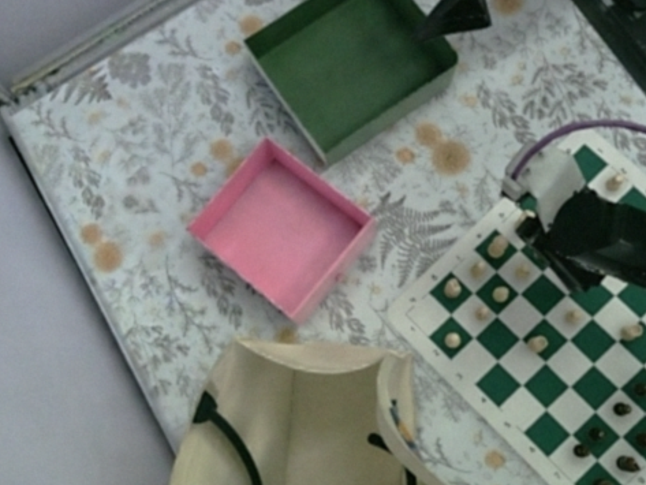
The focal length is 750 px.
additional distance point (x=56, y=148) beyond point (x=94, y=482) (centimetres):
30.7
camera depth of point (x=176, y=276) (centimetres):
94.1
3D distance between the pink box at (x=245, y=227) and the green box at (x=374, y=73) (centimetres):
26.0
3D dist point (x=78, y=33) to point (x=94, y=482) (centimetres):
68.7
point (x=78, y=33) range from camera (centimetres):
109.3
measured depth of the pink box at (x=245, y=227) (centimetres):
94.3
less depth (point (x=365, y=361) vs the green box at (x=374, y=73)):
point (x=365, y=361)
